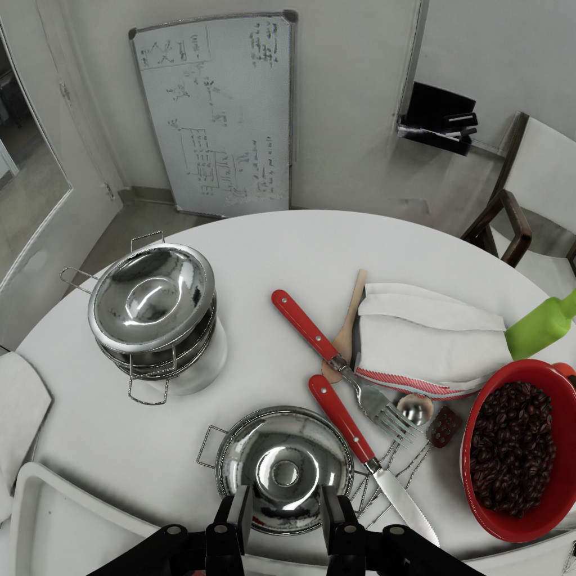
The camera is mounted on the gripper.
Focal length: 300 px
the red handled knife at (356, 436) z-depth (metres):
0.220
the dish towel at (457, 342) z-depth (metres):
0.246
pixel (93, 516) z-depth (metres):
0.174
the slotted turner at (449, 413) z-depth (metres):
0.233
pixel (27, 361) z-depth (metres):
0.254
